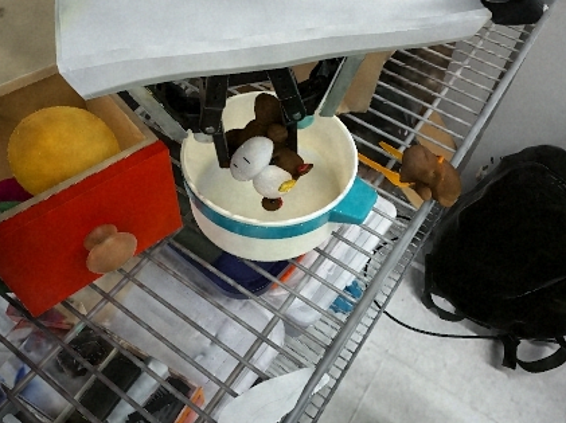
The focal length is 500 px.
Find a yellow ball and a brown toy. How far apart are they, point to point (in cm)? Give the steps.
Yellow ball: at (59, 132), depth ≈ 28.8 cm
Brown toy: at (256, 143), depth ≈ 31.6 cm
Gap across the image ≈ 11.2 cm
Depth gap = 31.6 − 28.8 = 2.8 cm
Total distance = √(gap across the image² + depth gap²) = √(11.2² + 2.8²) = 11.5 cm
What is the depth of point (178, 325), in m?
0.76
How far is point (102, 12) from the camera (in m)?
0.15
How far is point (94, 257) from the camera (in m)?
0.29
